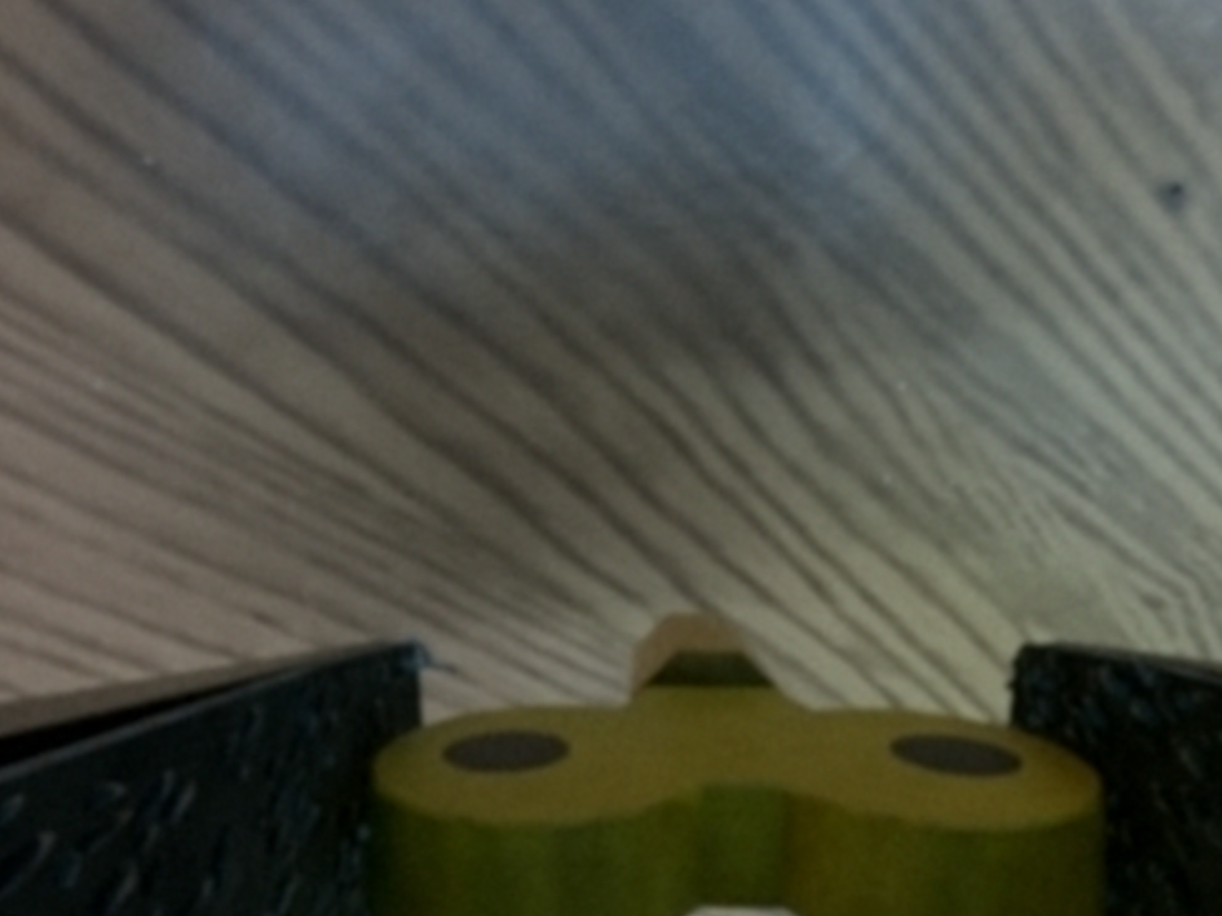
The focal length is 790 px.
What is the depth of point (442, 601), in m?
0.138
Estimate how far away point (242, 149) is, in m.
0.094
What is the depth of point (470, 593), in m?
0.138
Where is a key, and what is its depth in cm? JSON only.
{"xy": [738, 776], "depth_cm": 5.1}
